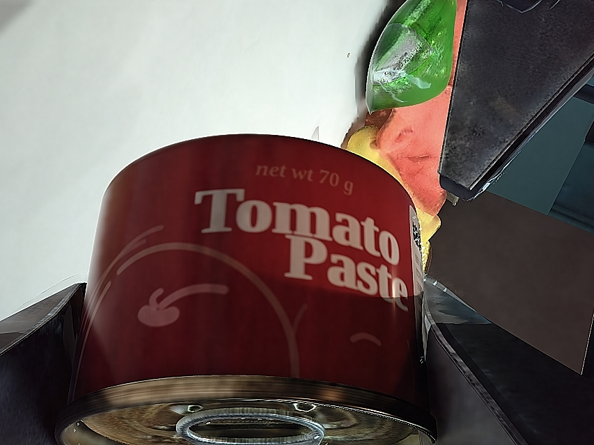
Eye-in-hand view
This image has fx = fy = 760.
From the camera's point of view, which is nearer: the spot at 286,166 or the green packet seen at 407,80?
The spot at 286,166
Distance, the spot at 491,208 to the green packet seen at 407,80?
0.475m
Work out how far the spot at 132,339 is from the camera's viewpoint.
0.095m
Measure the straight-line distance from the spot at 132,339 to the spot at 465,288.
0.926m
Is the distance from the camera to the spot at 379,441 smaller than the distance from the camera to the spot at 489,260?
Yes
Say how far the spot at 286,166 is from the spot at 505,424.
0.045m
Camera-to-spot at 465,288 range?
0.986m
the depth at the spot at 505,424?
0.075m
